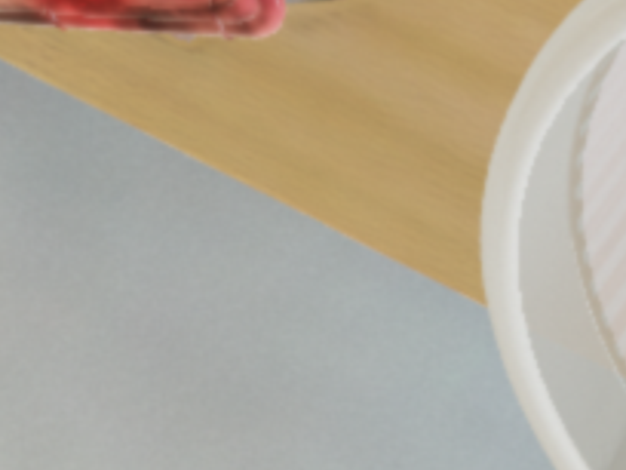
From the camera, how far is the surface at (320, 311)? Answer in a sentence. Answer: I'd say 1.31 m.
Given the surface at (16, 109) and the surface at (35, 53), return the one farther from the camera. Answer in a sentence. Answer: The surface at (16, 109) sits farther back.
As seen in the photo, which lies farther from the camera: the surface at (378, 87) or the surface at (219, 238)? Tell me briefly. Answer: The surface at (219, 238).
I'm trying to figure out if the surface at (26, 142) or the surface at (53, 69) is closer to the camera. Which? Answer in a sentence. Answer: The surface at (53, 69) is closest.
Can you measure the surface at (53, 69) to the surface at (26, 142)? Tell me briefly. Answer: About 0.86 m, straight-line.
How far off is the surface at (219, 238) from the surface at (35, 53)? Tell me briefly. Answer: Somewhere around 0.85 m.
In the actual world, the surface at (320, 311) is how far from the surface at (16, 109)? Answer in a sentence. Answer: I get 0.21 m.
